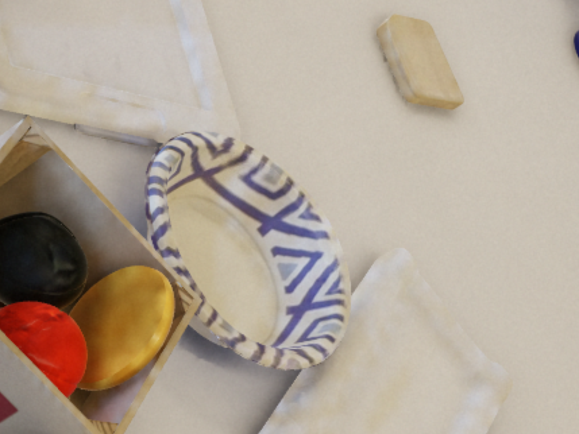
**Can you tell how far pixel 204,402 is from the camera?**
1.17 m from the camera.

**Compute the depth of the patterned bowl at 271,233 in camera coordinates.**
Close to 1.27 m.

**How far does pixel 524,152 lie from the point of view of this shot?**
Maybe 1.57 m.

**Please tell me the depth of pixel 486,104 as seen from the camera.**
The camera is 1.57 m from pixel 486,104.

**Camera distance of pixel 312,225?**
Maybe 1.26 m.

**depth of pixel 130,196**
It's roughly 1.21 m from the lens.

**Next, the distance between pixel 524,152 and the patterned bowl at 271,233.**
The distance is about 0.36 m.

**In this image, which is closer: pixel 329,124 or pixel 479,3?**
Pixel 329,124, I think.

